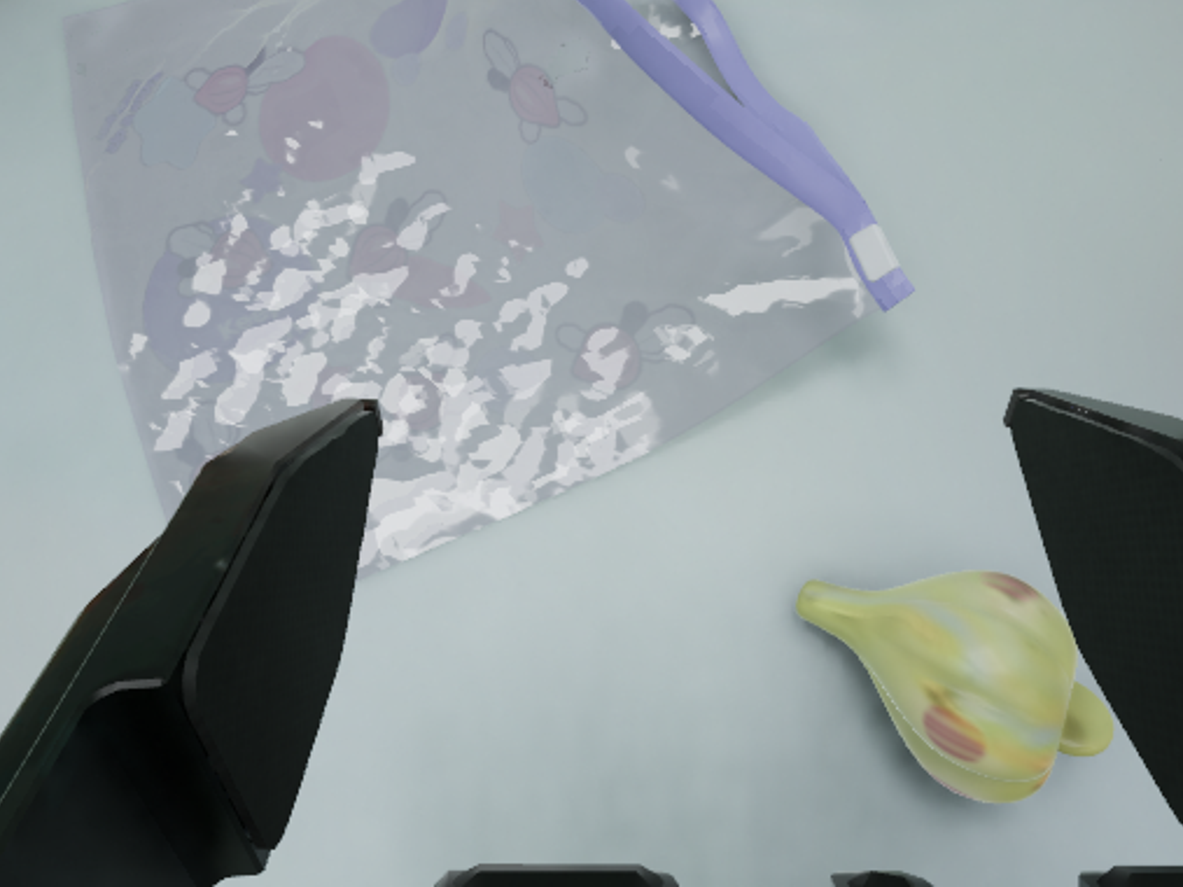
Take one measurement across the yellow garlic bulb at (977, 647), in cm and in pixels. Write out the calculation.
True size ≈ 5.3 cm
Edge pixels: (891, 718), (1042, 595)
Size in pixels = √((1042 - 891)² + (718 - 595)²) = 195 px
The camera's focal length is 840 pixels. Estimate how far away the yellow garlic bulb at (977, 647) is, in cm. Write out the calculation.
Depth = focal length · true size / size in pixels = 840 · 5.3 / 195 = 22.8 cm
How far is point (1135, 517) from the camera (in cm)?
8.4
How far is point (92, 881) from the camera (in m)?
0.059
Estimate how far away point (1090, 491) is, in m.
0.091
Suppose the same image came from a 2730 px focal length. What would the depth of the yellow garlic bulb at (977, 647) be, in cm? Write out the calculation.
Depth = focal length · true size / size in pixels = 2730 · 5.3 / 195 = 74.2 cm
